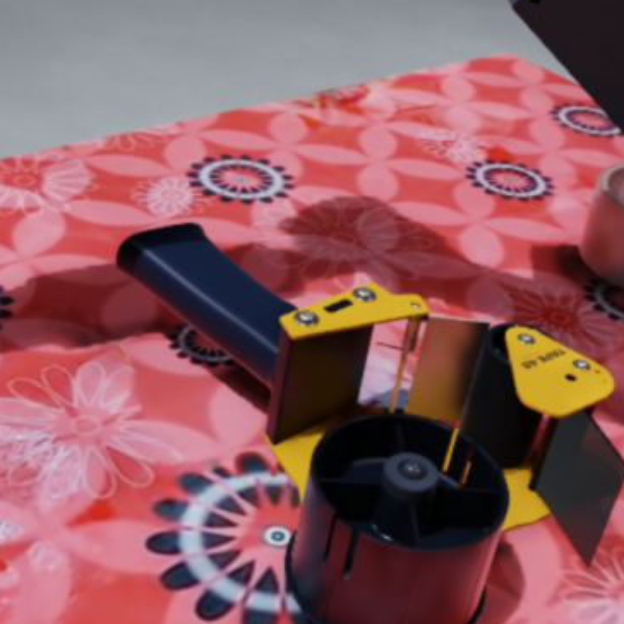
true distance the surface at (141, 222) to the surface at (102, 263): 2.0 inches
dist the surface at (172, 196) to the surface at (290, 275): 4.3 inches
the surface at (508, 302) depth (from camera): 24.7 inches
